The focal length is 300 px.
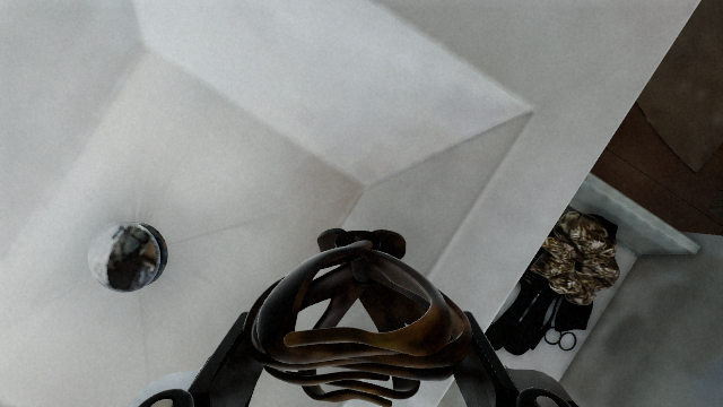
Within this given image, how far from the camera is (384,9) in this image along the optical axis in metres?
0.18

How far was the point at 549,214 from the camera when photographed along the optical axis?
18.6cm

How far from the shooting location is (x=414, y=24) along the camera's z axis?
18.5 centimetres

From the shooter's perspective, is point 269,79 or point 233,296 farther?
point 233,296

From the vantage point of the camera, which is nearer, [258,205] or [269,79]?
[269,79]

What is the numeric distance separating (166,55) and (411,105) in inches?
9.93

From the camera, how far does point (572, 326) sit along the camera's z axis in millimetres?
443

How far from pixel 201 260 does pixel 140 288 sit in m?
0.07

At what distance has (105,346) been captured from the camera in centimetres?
30.7

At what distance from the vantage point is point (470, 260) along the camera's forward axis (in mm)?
186

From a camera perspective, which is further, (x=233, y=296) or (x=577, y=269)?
(x=577, y=269)

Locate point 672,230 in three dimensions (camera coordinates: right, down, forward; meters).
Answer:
(0.394, 0.034, 0.385)

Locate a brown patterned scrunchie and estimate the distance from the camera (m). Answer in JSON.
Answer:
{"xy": [568, 263], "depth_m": 0.410}

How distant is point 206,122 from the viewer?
0.30m

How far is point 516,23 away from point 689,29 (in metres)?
1.48

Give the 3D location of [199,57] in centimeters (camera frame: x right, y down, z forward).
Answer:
(-15.0, -13.5, 28.1)

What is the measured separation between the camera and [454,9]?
0.606 ft

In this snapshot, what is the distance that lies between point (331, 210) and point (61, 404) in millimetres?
331
